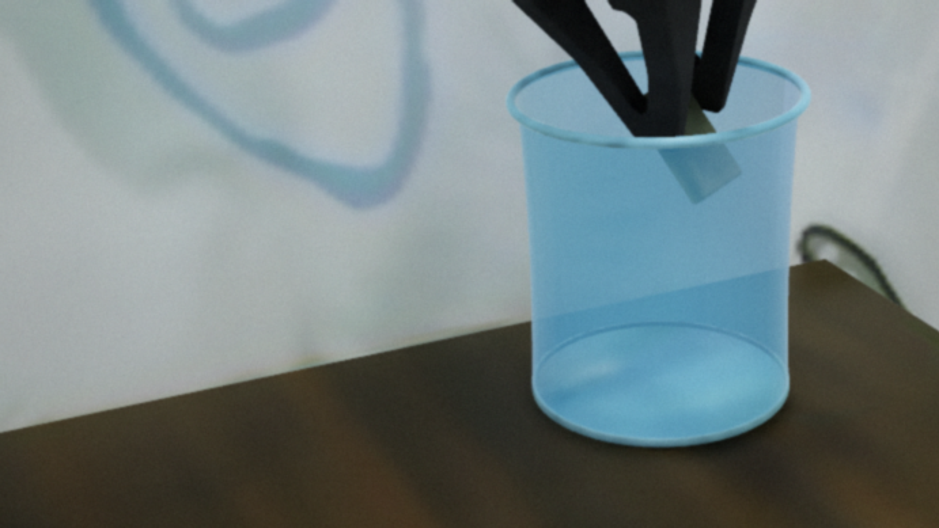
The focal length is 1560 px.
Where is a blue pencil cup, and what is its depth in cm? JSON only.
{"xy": [657, 326], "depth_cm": 44.1}
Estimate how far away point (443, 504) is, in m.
0.43
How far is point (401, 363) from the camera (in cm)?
51.4
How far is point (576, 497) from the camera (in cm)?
43.4
